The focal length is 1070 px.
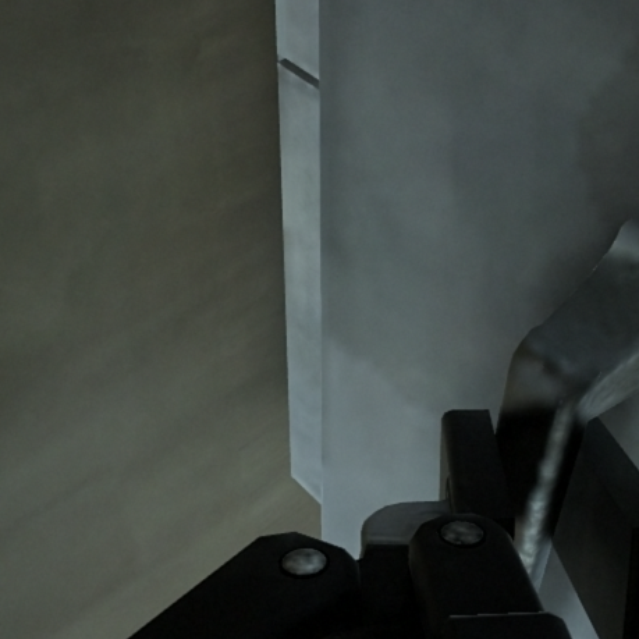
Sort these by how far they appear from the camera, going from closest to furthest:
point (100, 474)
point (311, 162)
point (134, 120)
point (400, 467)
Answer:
1. point (400, 467)
2. point (311, 162)
3. point (134, 120)
4. point (100, 474)

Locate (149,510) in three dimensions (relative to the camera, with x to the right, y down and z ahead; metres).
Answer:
(-0.199, 0.224, 1.264)

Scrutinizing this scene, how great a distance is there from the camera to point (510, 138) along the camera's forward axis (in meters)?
0.17

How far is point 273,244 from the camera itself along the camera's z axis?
113.6 cm

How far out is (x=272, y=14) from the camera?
3.101 ft

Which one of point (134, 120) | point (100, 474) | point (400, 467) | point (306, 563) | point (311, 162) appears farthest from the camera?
point (100, 474)

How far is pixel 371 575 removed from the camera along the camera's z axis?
12.6cm

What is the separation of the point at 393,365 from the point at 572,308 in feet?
0.29

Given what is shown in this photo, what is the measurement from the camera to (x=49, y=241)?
0.92 meters

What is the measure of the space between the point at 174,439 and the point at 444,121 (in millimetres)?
1068

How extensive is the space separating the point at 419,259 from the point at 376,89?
35 millimetres

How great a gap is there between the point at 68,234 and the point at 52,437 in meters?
0.24

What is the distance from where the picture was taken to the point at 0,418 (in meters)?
1.00

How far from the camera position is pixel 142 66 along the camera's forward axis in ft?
2.88

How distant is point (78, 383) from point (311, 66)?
1.429 ft

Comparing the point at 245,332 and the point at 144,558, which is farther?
the point at 144,558

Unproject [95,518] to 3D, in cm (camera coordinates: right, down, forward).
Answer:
(-24.9, 22.1, 119.8)

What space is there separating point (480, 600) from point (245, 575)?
25mm

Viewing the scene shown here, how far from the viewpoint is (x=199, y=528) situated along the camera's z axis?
136.7 centimetres

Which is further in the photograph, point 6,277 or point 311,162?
point 6,277

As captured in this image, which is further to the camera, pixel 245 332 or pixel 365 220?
pixel 245 332

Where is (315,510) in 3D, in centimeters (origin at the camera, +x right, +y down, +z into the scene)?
(-0.6, 27.8, 156.5)

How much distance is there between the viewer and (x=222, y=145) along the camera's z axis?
3.270ft
